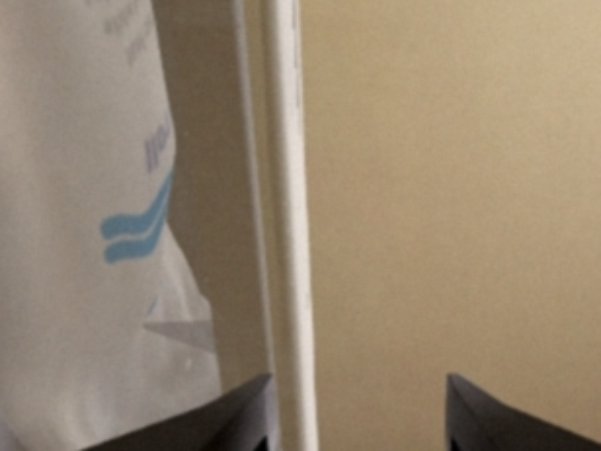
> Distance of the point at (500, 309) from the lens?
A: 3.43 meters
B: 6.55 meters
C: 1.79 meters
C: 1.79 meters
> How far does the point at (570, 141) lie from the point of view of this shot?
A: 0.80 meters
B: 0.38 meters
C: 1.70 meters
C: 1.70 meters
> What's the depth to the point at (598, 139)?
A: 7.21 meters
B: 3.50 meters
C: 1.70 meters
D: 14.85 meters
C: 1.70 meters
